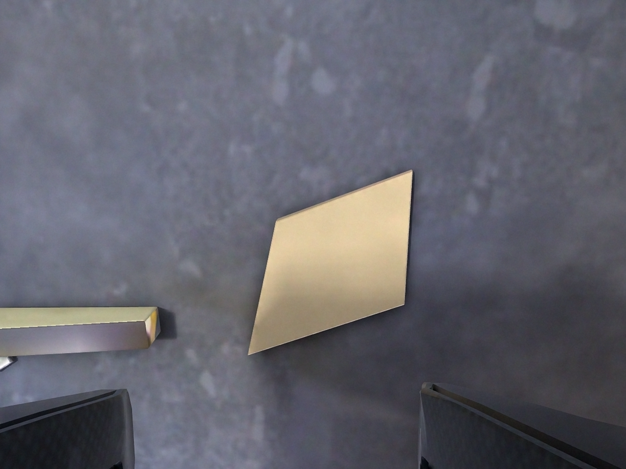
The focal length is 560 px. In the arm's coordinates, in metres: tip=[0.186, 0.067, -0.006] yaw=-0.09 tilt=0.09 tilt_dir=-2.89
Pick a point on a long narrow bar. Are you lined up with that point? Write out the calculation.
Long narrow bar: pixel (123, 331)
Where the gripper would land: (310, 316)
Offset right in the image ~ -0.041 m
Offset up in the image ~ -0.002 m
Image right, in the arm's axes = (cos(yaw), sin(yaw)) = (cos(-0.09), sin(-0.09)) = (0.996, -0.090)
Image up, in the arm's axes = (-sin(yaw), cos(yaw)) = (0.090, 0.996)
Move = offset right * image right + offset up * image up = -0.041 * (0.996, -0.090) + (-0.002) * (0.090, 0.996) = (-0.041, 0.002) m
Goal = tip + move = (0.186, 0.067) + (-0.041, 0.002) = (0.145, 0.069) m
Distance to move = sqrt((-0.041)**2 + 0.002**2) = 0.041 m
Lined up (within 0.02 m)? 0.041 >= 0.02, so no
